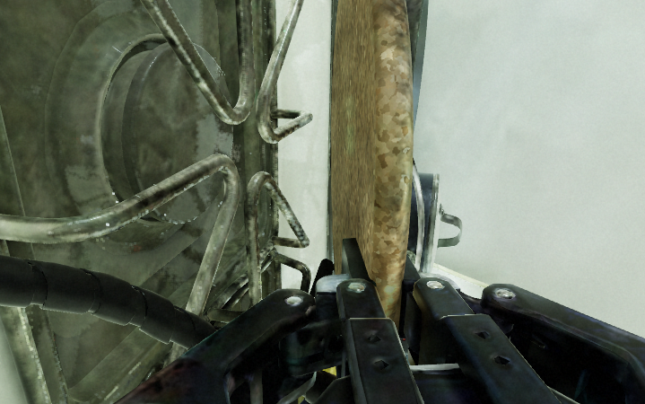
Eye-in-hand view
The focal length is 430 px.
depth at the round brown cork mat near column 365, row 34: 0.14 m
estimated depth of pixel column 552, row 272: 0.81 m
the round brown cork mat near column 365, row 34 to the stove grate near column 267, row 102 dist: 0.09 m
